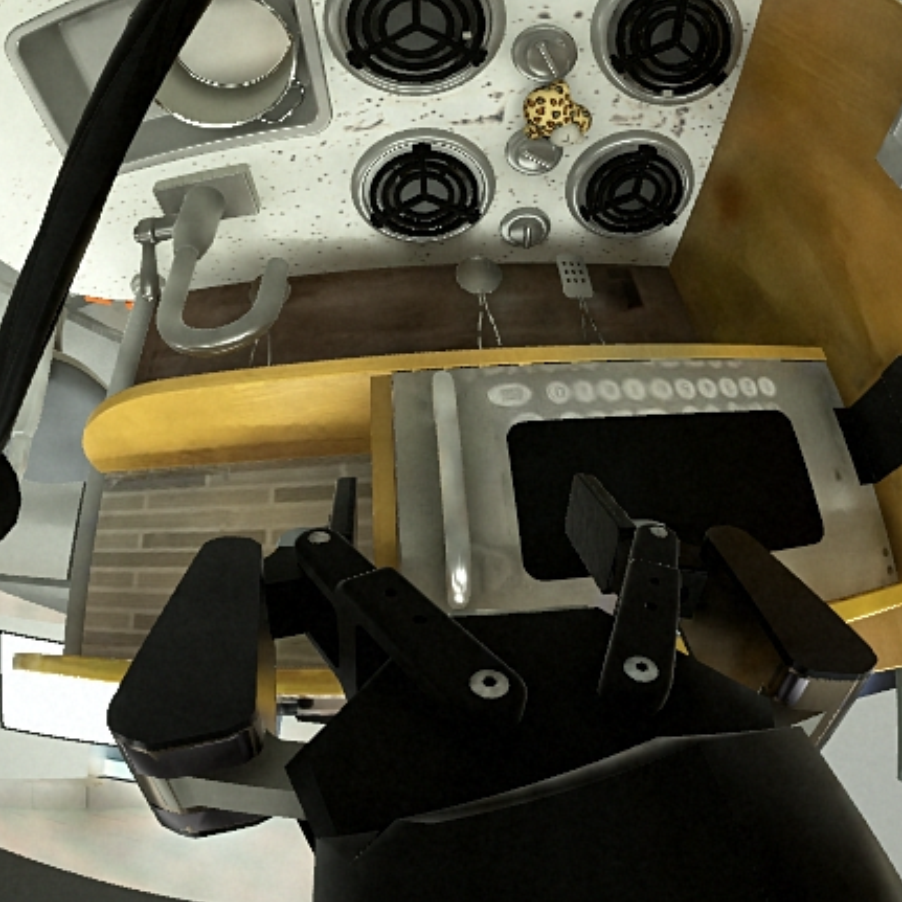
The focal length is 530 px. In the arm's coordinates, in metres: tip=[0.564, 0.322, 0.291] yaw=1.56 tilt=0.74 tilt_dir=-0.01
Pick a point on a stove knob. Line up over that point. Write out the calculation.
Stove knob: pixel (530, 49)
Where the gripper would land: (414, 54)
Offset right in the picture ≈ 0.085 m
Offset up in the picture ≈ 0.017 m
Picture right, in the arm's axes = (cos(yaw), sin(yaw)) = (cos(1.56), sin(1.56)) = (0.011, 1.000)
Picture up, in the arm's axes = (-sin(yaw), cos(yaw)) = (-1.000, 0.011)
Move = offset right * picture right + offset up * picture up = 0.085 * (0.011, 1.000) + 0.017 * (-1.000, 0.011) = (-0.016, 0.085) m
New position = tip + move = (0.564, 0.322) + (-0.016, 0.085) = (0.548, 0.407) m
Length of the move = sqrt((-0.016)^2 + 0.085^2) = 0.086 m
Lined up already (within 0.02 m)? 0.086 >= 0.02, so no
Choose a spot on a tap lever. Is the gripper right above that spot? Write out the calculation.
Tap lever: pixel (149, 268)
Where the gripper would land: (414, 54)
Offset right in the picture ≈ -0.230 m
Offset up in the picture ≈ -0.156 m
Picture right, in the arm's axes = (cos(yaw), sin(yaw)) = (cos(1.56), sin(1.56)) = (0.011, 1.000)
Picture up, in the arm's axes = (-sin(yaw), cos(yaw)) = (-1.000, 0.011)
Move = offset right * picture right + offset up * picture up = -0.230 * (0.011, 1.000) + (-0.156) * (-1.000, 0.011) = (0.153, -0.232) m
New position = tip + move = (0.564, 0.322) + (0.153, -0.232) = (0.717, 0.090) m
Length of the move = sqrt(0.153^2 + (-0.232)^2) = 0.278 m
Lined up (within 0.02 m)? 0.278 >= 0.02, so no
